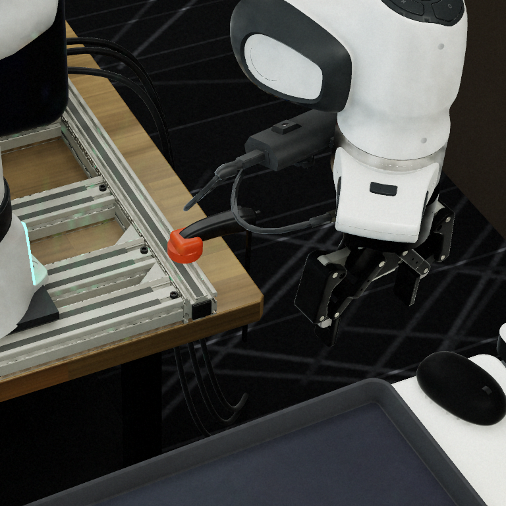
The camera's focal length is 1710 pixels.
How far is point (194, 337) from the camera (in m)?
1.797
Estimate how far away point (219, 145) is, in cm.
319.7
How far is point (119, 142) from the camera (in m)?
2.007
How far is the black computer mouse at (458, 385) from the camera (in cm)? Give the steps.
Actual span ≈ 9.7 cm
Edge pixels: (423, 360), (503, 417)
Apparent span = sqrt((503 - 423)^2 + (417 - 360)^2) = 98 px
Depth = focal length * actual span / apparent span = 1710 * 9.7 / 98 = 169.3 cm
